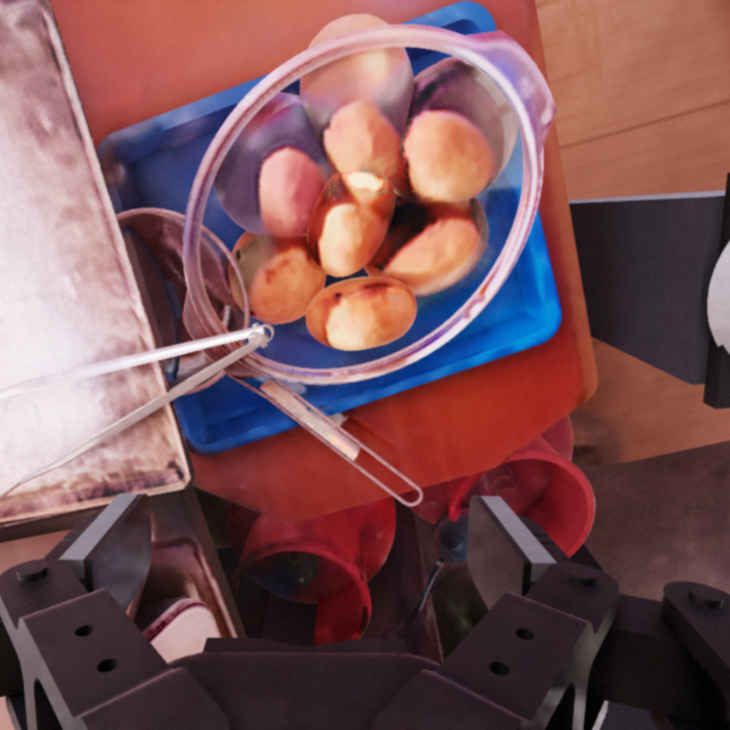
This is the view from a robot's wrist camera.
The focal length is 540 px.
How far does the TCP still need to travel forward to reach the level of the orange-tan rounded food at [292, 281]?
around 11.9 in
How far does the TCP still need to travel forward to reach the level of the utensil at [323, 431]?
around 13.0 in
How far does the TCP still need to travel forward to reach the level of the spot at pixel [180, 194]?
around 14.0 in
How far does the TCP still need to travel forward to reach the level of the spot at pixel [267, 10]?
around 13.4 in
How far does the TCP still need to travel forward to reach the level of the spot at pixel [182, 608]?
around 9.9 in
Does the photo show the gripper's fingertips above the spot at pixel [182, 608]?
yes
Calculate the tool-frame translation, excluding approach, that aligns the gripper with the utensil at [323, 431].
0.4 in right, then 2.7 in down
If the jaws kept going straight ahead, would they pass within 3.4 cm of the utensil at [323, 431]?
no
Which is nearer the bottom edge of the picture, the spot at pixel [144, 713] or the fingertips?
the spot at pixel [144, 713]
